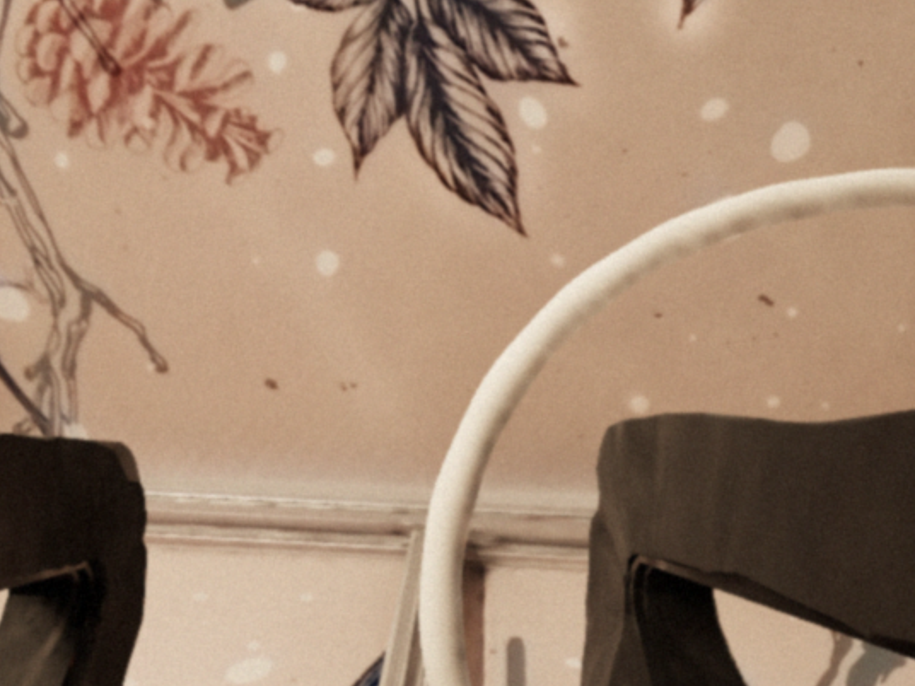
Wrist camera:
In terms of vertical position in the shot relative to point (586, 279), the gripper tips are further down.
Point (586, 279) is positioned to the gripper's right.
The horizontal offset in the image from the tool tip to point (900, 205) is 5 centimeters to the right.
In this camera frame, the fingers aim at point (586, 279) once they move up.
